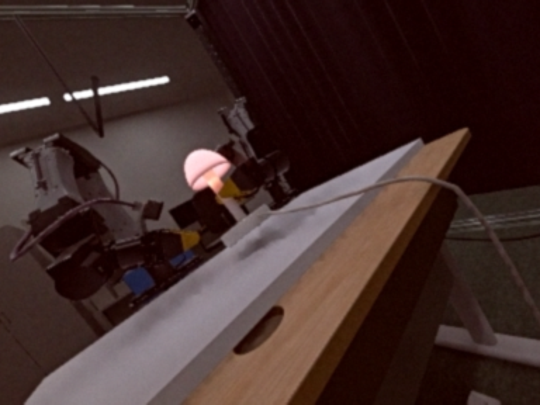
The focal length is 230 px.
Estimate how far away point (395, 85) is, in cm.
150.2
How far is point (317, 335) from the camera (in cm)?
16.8
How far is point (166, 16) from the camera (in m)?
1.670
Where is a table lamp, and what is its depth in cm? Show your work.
Position in the image: (210, 163)
Opposite edges: (187, 157), (251, 230)
Apparent span = √((251 − 187)² + (230 − 157)²) = 97 px
True span ≈ 19.0 cm
Distance from the camera = focal length × true span / apparent span = 230 × 19.0 / 97 = 45.1 cm
